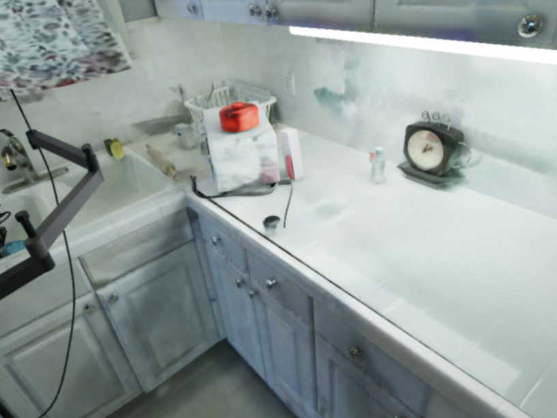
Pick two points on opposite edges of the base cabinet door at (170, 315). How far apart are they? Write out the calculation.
Physical size ≈ 38.6 cm
Edges: (119, 341), (208, 297)
Size in pixels = √((208 - 119)² + (341 - 297)²) = 99 px
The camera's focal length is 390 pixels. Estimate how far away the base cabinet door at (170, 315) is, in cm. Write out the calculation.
Depth = focal length · physical size / size in pixels = 390 · 38.6 / 99 = 152.1 cm
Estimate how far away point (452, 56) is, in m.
1.08
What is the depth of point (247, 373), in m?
1.81
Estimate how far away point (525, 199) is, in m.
1.09
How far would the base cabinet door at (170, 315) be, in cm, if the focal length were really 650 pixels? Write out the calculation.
Depth = focal length · physical size / size in pixels = 650 · 38.6 / 99 = 253.4 cm
